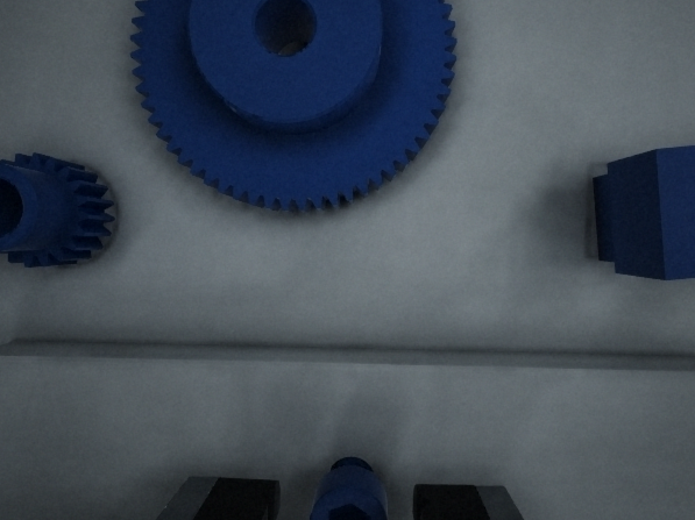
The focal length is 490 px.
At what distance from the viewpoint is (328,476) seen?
0.280ft

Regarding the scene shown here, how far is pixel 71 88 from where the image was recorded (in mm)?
107

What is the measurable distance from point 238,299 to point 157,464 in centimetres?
3.5

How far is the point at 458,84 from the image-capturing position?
0.10 metres

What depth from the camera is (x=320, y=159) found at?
9.6cm

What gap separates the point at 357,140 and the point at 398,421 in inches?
2.14

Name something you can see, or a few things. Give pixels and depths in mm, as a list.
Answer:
- blue round gear (285, 139): 96 mm

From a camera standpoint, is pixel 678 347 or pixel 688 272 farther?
pixel 678 347

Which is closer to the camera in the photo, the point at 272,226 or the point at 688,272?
the point at 688,272

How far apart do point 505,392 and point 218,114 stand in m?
0.08

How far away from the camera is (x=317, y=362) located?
0.09m

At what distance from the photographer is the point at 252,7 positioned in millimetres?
85

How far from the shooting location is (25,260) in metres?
0.10

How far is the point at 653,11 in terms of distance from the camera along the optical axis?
0.335ft

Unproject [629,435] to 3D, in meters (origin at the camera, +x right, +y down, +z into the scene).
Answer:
(0.053, 0.033, 0.092)

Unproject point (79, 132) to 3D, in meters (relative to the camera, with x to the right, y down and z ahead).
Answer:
(-0.057, -0.027, 0.107)

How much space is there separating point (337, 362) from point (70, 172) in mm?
64
